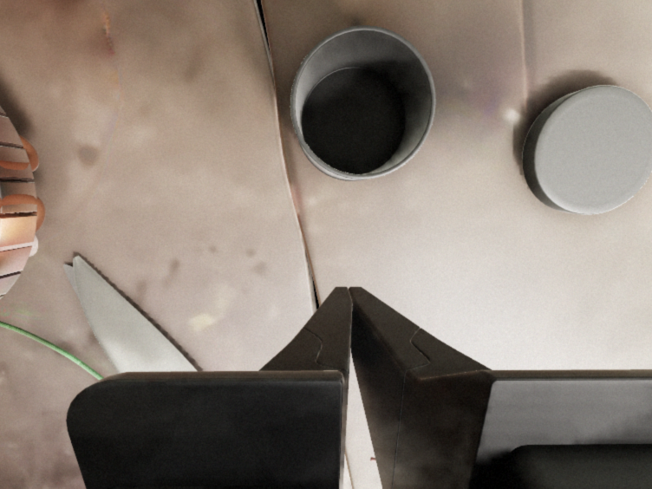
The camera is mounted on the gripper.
Would the dark grey container at pixel (369,97) make it through a 3.3 centimeters-wide passage?
no
When you look at this photo, can you tell me which of the two, the dark grey container at pixel (369,97) or the loose green wire, is positioned farther away from the camera that took it?
the loose green wire
